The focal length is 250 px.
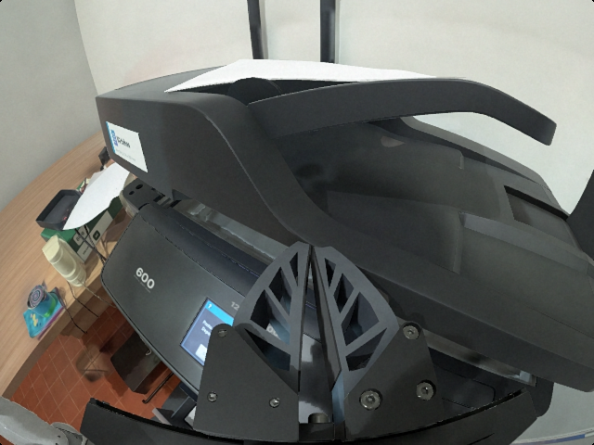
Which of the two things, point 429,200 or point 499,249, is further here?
point 429,200

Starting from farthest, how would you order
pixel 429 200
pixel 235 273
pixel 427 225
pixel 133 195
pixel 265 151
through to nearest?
pixel 133 195 → pixel 235 273 → pixel 429 200 → pixel 427 225 → pixel 265 151

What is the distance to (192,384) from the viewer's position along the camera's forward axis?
15.3 cm

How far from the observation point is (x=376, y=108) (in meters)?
0.085

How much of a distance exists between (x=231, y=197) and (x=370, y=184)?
0.369ft

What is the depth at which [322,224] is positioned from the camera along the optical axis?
4.81 inches

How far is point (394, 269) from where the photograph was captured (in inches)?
4.07

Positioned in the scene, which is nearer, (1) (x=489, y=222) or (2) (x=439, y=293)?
(2) (x=439, y=293)

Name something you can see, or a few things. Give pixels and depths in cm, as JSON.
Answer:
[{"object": "white paper sheet", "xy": [95, 205], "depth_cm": 55.6}, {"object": "dark grey pole", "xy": [328, 28], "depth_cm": 38.7}, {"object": "flat turquoise rectangular slab", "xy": [39, 322], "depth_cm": 44.3}]

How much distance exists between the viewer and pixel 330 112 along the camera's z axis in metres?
0.096

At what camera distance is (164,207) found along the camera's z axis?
0.243 metres

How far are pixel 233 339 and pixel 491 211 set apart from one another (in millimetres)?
187

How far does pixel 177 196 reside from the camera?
0.552 ft

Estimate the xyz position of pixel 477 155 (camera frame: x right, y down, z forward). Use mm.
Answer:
(234, -87, 265)

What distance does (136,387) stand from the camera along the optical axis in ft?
2.889

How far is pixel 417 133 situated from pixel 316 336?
0.284 m

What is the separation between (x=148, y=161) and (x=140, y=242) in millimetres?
99

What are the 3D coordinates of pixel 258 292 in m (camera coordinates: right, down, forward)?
(-0.013, 0.024, 0.086)
